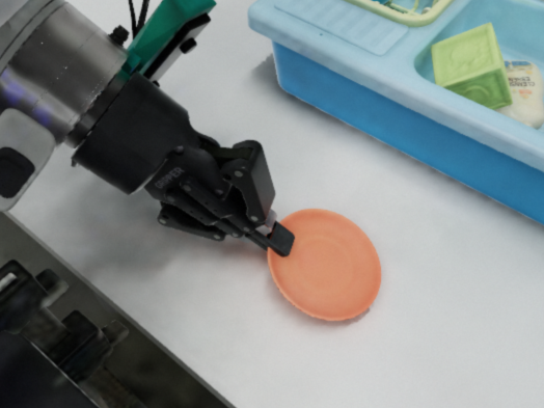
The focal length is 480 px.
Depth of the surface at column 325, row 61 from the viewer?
Approximately 0.438 meters

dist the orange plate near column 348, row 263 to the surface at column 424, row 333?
Approximately 0.080 meters

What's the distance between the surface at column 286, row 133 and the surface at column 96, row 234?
Approximately 0.213 meters

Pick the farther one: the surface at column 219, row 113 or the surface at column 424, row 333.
The surface at column 219, row 113

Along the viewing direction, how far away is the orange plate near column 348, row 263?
Approximately 0.401 meters

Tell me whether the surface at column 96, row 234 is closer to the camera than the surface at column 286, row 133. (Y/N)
Y

